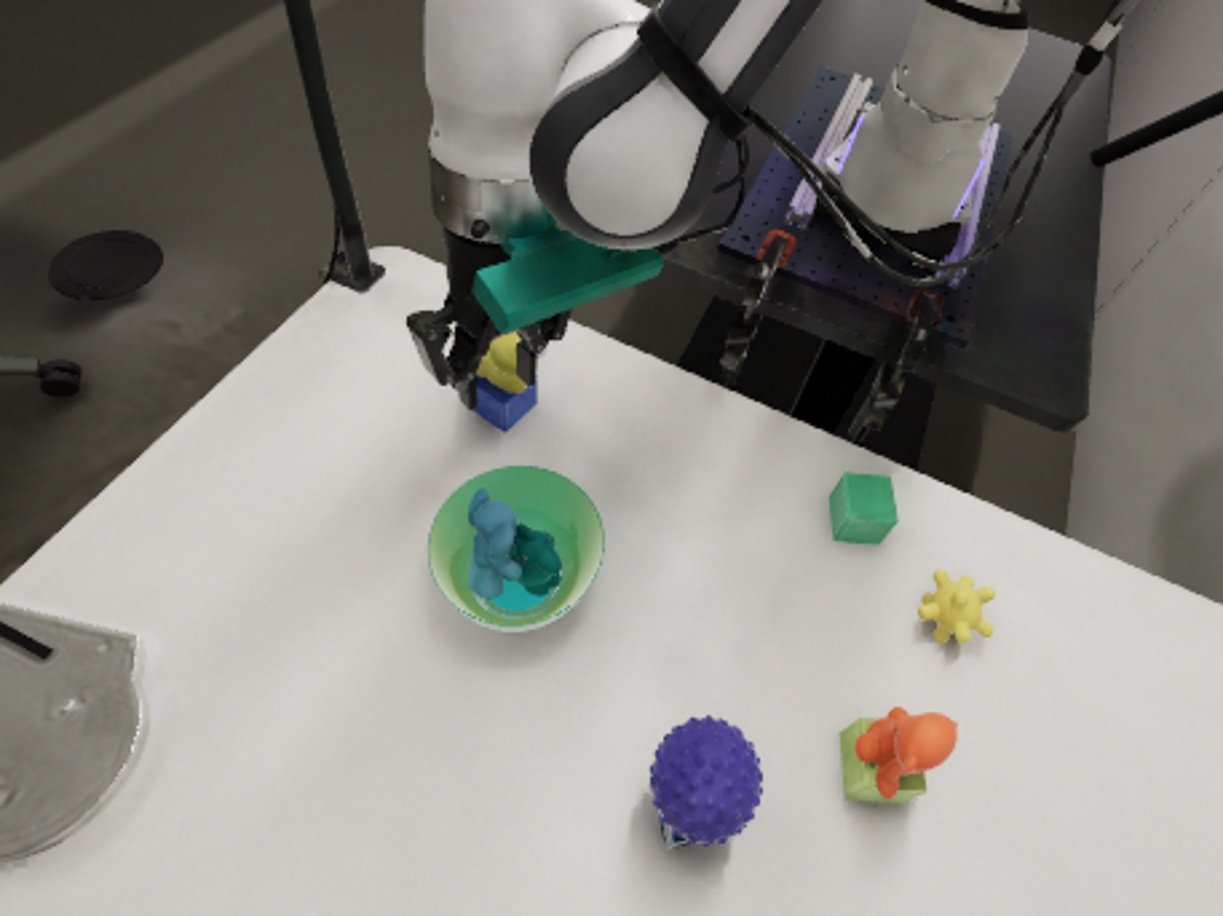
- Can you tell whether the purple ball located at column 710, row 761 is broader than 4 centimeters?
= yes
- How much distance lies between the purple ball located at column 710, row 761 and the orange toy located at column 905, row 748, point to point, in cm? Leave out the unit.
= 15.4
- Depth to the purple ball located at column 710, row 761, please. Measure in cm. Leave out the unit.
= 53.7
